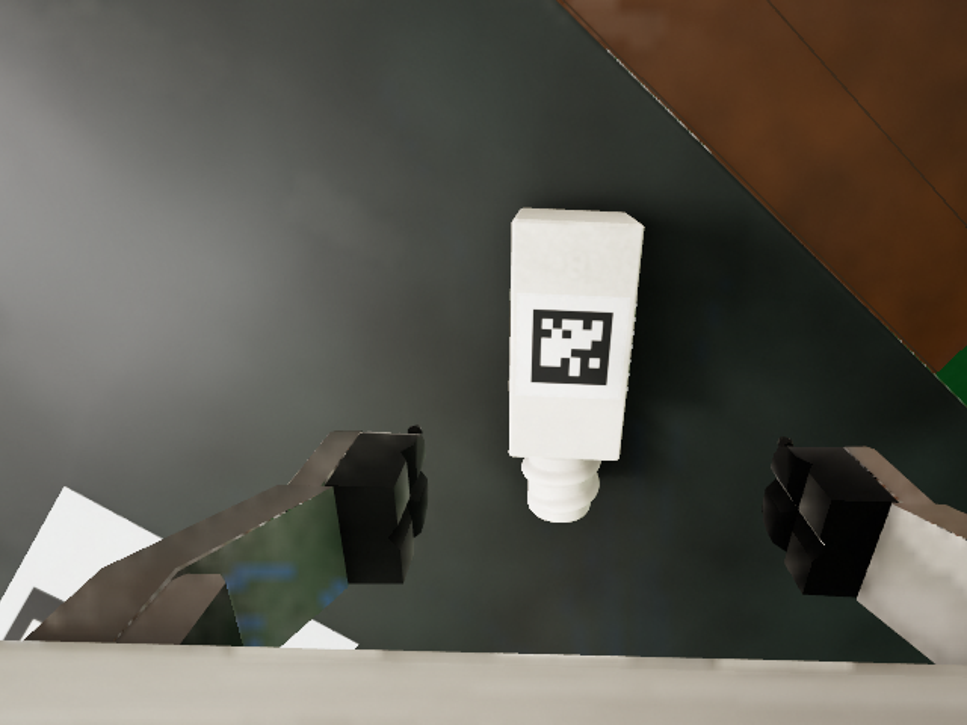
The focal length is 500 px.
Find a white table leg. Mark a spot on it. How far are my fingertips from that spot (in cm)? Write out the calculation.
Where the fingertips would meet: at (598, 472), depth ≈ 8.9 cm
White table leg: at (583, 304), depth ≈ 12.0 cm
Forward = object depth - fingertip depth = 12.0 - 8.9 = 3.1 cm
Right of the fingertips ≈ 0.0 cm
Down from the fingertips ≈ -3.3 cm
Straight-line distance = sqrt(forward^2 + right^2 + down^2) = sqrt(3.1^2 + 0.0^2 + (-3.3)^2) = 4.5 cm
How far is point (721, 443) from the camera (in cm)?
16.9
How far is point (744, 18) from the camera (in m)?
0.74
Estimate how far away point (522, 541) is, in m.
0.18
